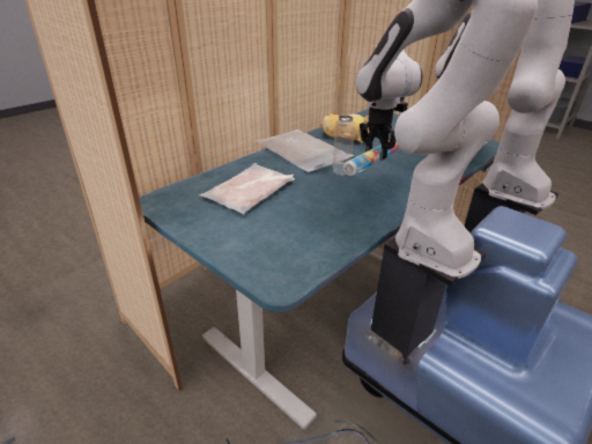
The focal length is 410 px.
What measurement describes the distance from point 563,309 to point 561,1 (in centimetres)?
97.3

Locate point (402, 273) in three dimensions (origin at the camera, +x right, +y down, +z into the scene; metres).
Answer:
(0.293, 0.141, 1.117)

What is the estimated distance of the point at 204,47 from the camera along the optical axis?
5.443ft

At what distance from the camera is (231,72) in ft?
5.908

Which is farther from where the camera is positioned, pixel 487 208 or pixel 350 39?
pixel 350 39

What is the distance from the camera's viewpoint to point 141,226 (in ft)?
3.770

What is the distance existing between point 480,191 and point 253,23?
1185 mm

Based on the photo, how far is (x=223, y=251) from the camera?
1.092 m

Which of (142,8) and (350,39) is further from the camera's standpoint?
(350,39)

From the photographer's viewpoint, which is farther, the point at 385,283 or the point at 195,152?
the point at 195,152

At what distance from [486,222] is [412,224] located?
0.289 m

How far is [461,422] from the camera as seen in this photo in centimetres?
118.8

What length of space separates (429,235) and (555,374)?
62.7 centimetres

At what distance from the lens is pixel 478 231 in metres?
1.150

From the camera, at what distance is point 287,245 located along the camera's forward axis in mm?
1117

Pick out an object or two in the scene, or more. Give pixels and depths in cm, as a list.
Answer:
- grey frosted zip bag (297, 147): 163.6 cm

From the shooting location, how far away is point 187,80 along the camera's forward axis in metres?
1.656

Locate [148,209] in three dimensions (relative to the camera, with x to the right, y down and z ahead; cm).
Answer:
(-45.7, -3.8, 126.3)
